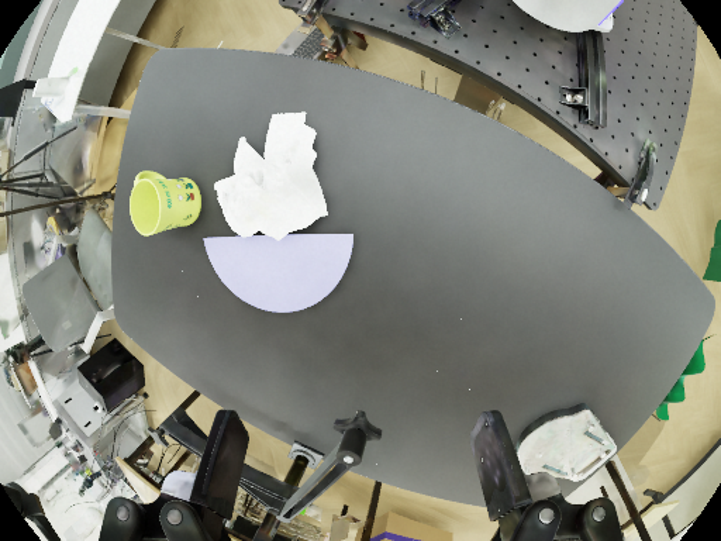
- Which way is the yellow green mug at pixel (162,204) from the gripper, left or right?
- left
- Is the point at (324,381) less than 90cm from where the fingers end? (yes/no)
- yes
- Is my hand nearer to the lilac half round sheet at pixel (238,265) or to the crumpled white sheet at pixel (276,181)?
- the crumpled white sheet
- Find the gripper displacement, left-right and up-down in the camera view, that aligns it with the point at (379,183). I need it in centimetres.
- right 2.4cm; up 2.1cm
- Relative to my gripper, is the point at (423,50) on the left or the right?
- right
- So how far away from us is the yellow green mug at pixel (162,204) in this picture (centimetres)?
- about 33.4cm
- Tell me how much farther the gripper must advance to line up with the point at (379,183). I need it in centimetres.
- about 30.2cm
